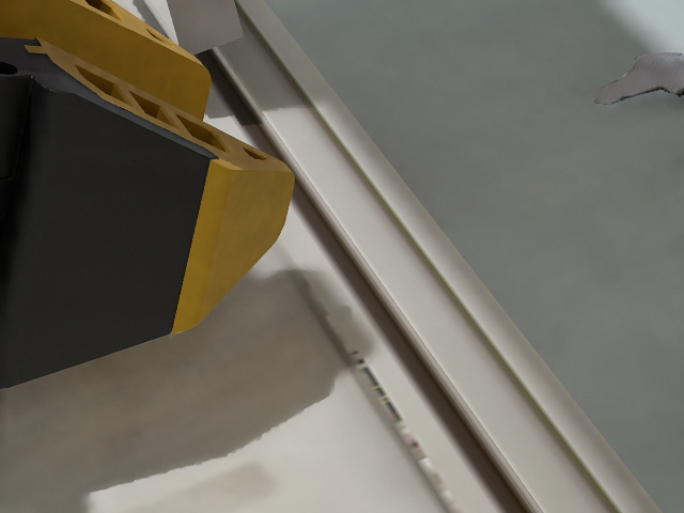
Report the depth value at pixel column 158, row 37. (in centimetres)
Answer:
54.7 centimetres
Straight-line distance, pixel column 15, row 328 to pixel column 264, row 161? (in centimetres)
Answer:
6.0 centimetres
Judging from the image, how far is pixel column 158, row 37 from pixel column 141, row 52? (in centimetres)
Answer:
0.9 centimetres
Camera distance of pixel column 83, row 224? (in centimetres)
Answer:
46.9 centimetres
How much distance lies between pixel column 113, row 157 and pixel column 150, row 328, point to point? (in centimetres)
Answer:
3.7 centimetres
Tell me the distance between the camera and pixel column 113, row 157. (in centimetres)
Answer:
46.5 centimetres
